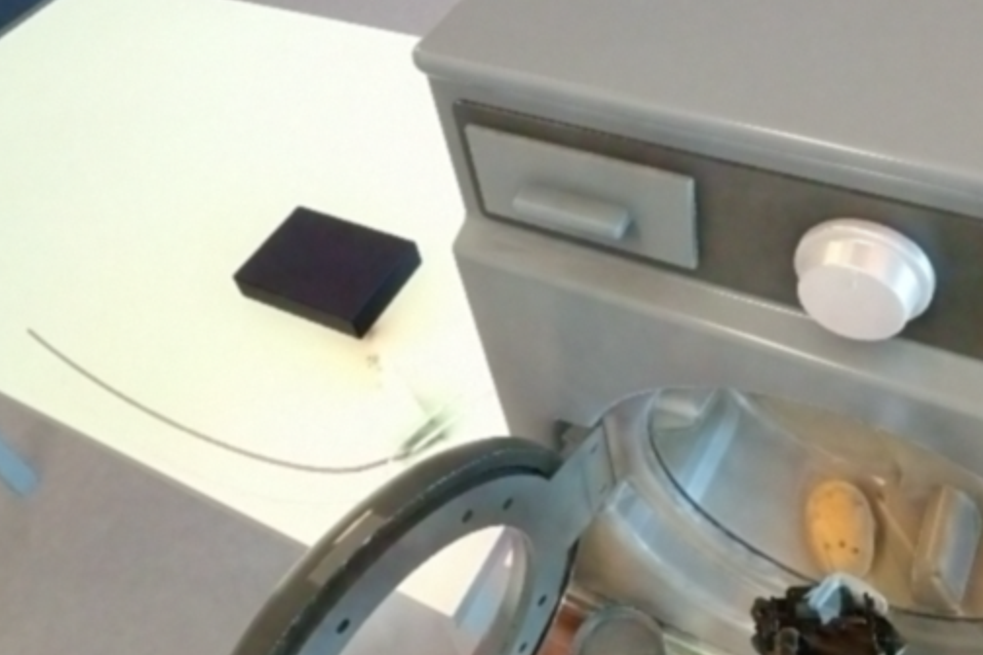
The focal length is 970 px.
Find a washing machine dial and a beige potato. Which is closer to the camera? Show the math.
Washing machine dial: at (859, 277), depth ~ 33.5 cm
Beige potato: at (845, 550), depth ~ 58.8 cm
Depths: 33.5 < 58.8
Closer to the camera: washing machine dial
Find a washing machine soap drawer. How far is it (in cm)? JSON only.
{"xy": [574, 193], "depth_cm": 40.0}
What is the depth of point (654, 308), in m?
0.416
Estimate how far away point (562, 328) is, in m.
0.458
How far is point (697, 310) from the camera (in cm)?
40.9
